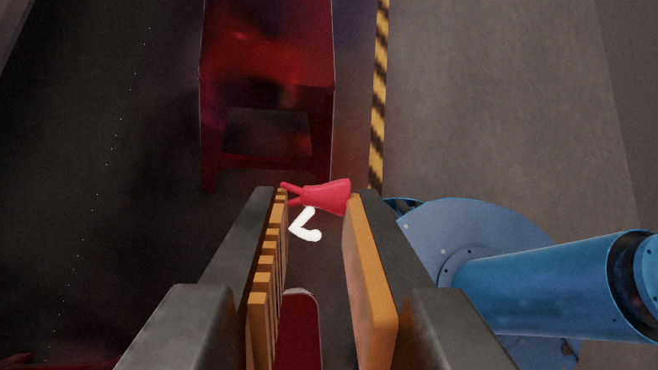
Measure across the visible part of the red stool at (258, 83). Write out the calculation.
Physical span ≈ 27.7 cm
Edges: (198, 83), (335, 83)
Span in pixels = 335 - 198 = 137 px
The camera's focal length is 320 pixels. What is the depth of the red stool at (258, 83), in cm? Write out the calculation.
Distance = focal length · physical span / span in pixels = 320 · 27.7 / 137 = 64.7 cm
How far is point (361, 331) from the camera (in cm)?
4.5
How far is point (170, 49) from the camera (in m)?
1.142
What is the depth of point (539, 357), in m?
0.777
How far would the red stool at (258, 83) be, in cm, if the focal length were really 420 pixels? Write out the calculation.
Distance = focal length · physical span / span in pixels = 420 · 27.7 / 137 = 84.9 cm
